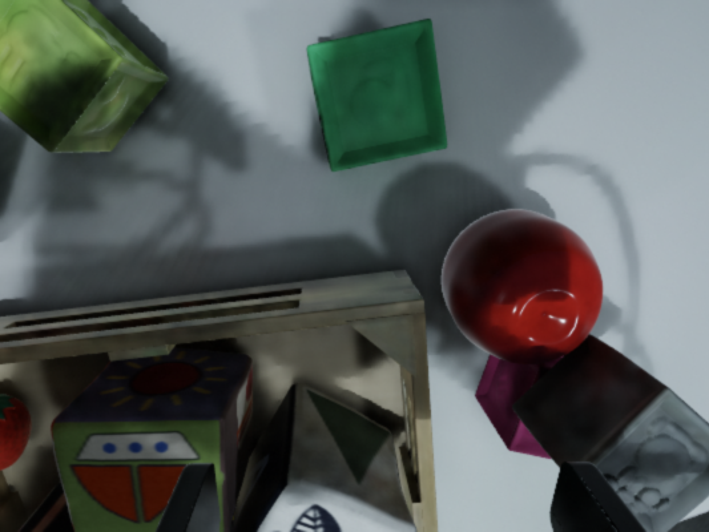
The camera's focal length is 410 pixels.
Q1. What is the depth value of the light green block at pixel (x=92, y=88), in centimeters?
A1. Around 17.1 centimeters.

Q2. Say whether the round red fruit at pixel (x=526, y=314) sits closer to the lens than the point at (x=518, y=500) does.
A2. Yes.

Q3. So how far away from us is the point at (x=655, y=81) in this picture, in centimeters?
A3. Around 23.8 centimeters.

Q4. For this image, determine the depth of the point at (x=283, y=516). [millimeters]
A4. Around 200 millimeters.

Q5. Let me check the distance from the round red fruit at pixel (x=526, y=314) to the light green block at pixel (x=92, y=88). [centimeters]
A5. Around 21.5 centimeters.

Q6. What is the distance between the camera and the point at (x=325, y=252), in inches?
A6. Around 10.0 inches.

